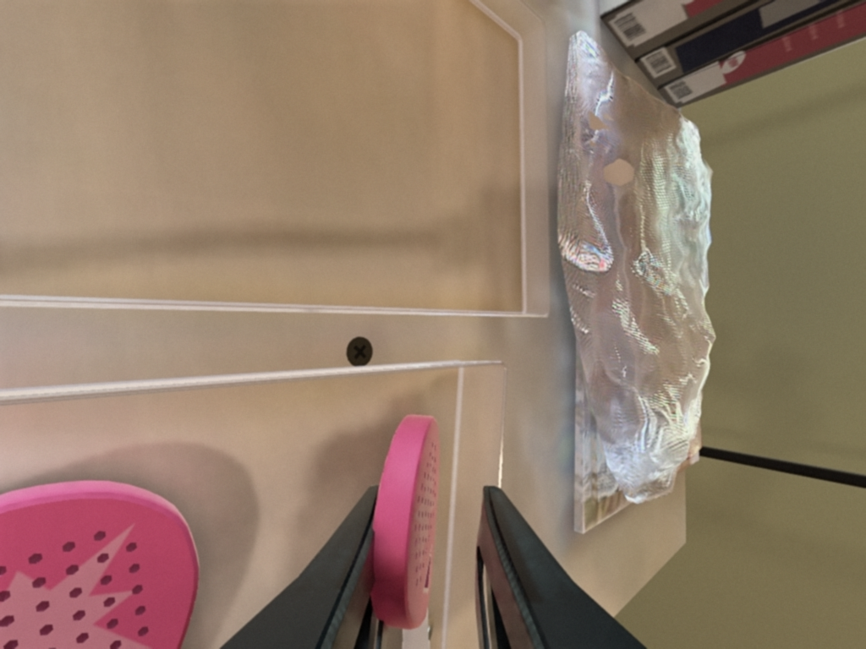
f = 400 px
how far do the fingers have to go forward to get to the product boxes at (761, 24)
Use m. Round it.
0.17 metres
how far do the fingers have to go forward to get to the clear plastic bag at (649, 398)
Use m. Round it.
0.09 metres
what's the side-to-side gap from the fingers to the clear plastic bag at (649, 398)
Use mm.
98 millimetres to the right
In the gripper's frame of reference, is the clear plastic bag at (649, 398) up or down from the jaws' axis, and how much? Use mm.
23 millimetres down
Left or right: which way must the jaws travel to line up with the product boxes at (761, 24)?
right
